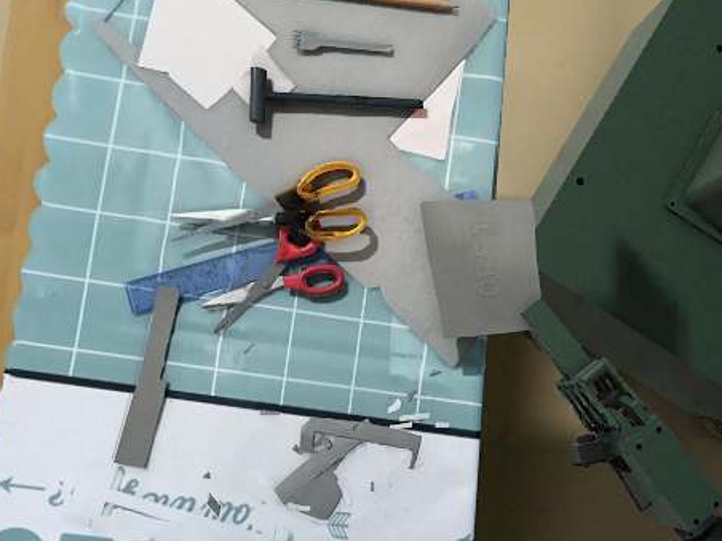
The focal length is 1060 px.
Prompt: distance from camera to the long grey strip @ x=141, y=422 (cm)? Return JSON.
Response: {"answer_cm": 92.5}

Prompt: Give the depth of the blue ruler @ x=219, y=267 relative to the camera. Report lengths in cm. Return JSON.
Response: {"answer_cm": 95.1}

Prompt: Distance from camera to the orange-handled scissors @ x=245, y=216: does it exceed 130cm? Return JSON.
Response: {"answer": false}

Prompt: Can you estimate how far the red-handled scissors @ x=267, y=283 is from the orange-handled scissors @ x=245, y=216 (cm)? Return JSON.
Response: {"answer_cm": 6.3}

